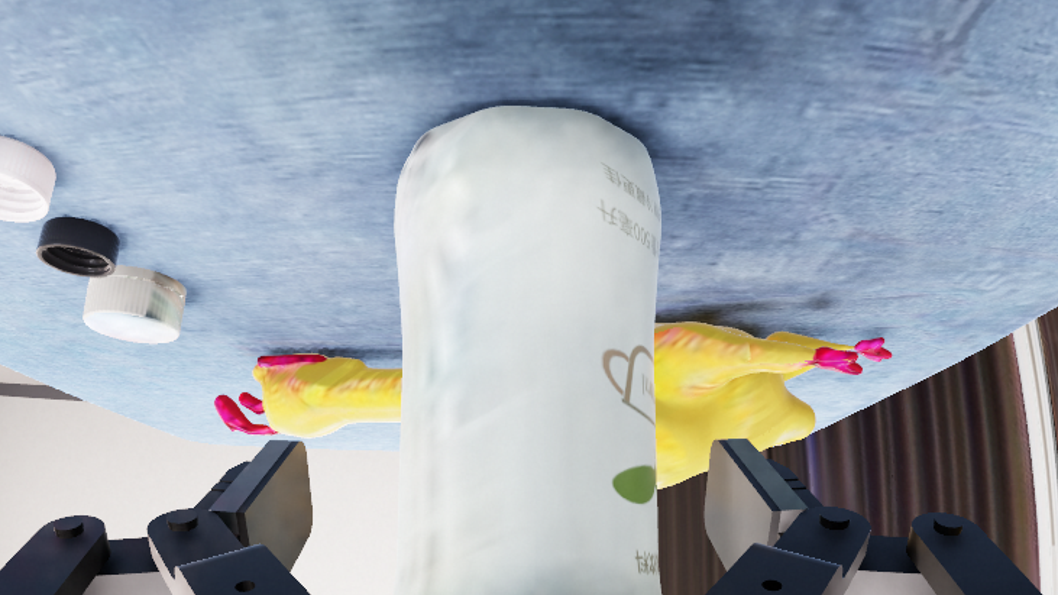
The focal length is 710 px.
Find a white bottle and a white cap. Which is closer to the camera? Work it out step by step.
White bottle: pixel (550, 453), depth ≈ 12.7 cm
White cap: pixel (5, 187), depth ≈ 17.4 cm
Compare the depths: 12.7 < 17.4
Closer: white bottle
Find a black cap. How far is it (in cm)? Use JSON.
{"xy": [75, 235], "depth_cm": 19.6}
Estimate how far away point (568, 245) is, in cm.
13.9
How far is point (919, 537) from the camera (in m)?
0.090
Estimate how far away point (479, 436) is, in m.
0.129
